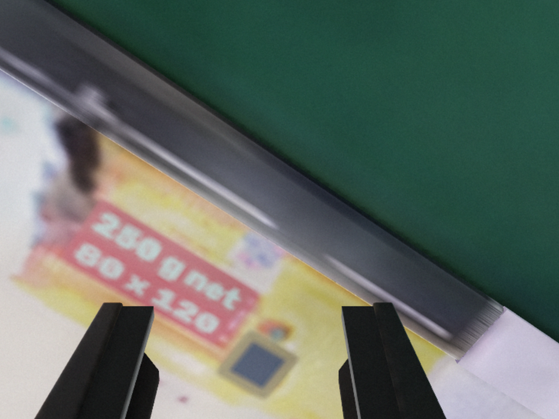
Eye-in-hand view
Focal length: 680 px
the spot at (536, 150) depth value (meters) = 0.204
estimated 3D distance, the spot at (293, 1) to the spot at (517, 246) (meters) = 0.104
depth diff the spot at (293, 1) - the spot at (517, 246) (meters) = -0.034
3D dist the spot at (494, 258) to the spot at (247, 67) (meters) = 0.098
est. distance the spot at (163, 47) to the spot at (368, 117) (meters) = 0.060
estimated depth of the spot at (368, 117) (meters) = 0.195
